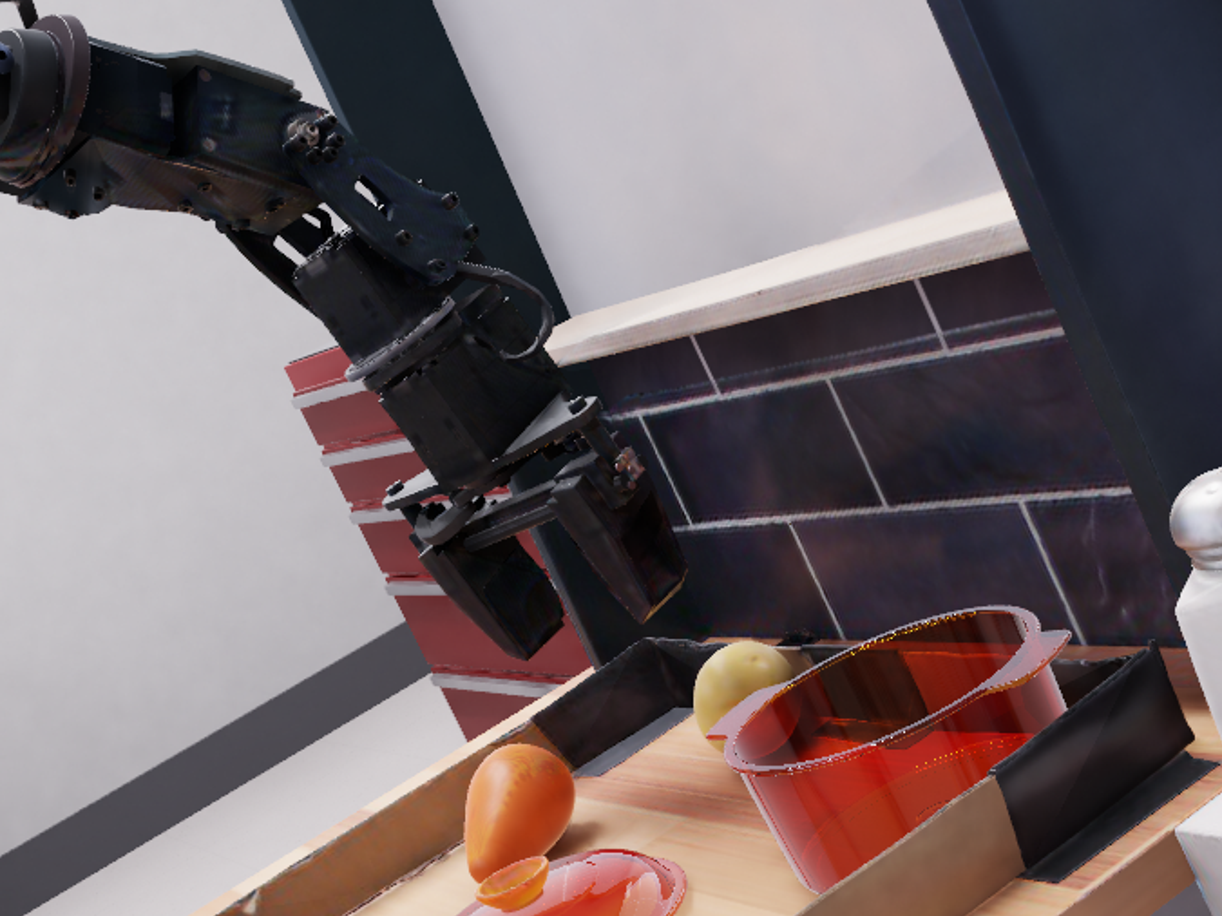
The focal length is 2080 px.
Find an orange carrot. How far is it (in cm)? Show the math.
Pixel: (527, 795)
Endpoints: (465, 813), (572, 813)
Size in the image = 572 - 465 = 107 px
True size ~ 3.3 cm
Distance from the camera = focal length * true size / size in the image = 2080 * 3.3 / 107 = 64.1 cm
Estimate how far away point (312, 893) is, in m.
0.682
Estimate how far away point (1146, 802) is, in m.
0.483
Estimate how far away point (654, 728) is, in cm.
72.1
